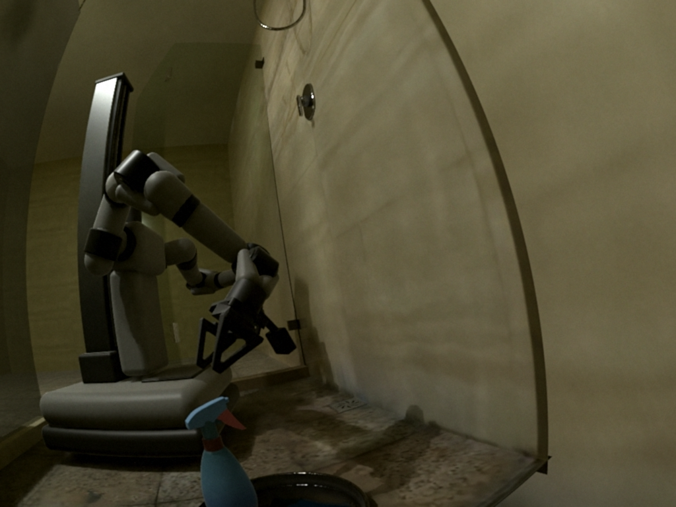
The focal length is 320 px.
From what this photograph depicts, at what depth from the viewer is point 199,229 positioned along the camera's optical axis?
53.1 centimetres

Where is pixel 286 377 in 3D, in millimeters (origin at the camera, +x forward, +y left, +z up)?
(1367, 230, -556)

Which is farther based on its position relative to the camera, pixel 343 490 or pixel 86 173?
pixel 86 173

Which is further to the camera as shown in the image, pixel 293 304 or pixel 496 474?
pixel 293 304

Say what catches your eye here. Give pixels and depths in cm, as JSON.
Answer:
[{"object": "chrome shower mixer valve", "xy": [307, 109], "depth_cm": 108.5}, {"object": "light blue spray bottle", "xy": [215, 477], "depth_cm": 36.0}, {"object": "stall door", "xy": [145, 131], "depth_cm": 163.7}]

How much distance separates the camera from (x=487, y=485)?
1.180 feet

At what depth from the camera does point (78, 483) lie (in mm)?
406

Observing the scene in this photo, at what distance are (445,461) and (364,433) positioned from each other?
0.830 feet

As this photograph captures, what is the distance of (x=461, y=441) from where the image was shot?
529 millimetres

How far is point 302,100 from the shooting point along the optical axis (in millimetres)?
1061

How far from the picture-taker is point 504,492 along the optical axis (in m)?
0.328

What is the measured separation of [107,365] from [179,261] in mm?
422

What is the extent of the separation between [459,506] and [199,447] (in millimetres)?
503

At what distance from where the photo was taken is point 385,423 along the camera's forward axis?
71.6cm

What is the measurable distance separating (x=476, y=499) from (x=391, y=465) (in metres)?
0.200

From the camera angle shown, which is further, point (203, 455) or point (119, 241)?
point (119, 241)

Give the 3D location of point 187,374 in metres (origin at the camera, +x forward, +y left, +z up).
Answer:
(0.723, 0.383, -0.309)

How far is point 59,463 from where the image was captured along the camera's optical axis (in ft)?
1.548
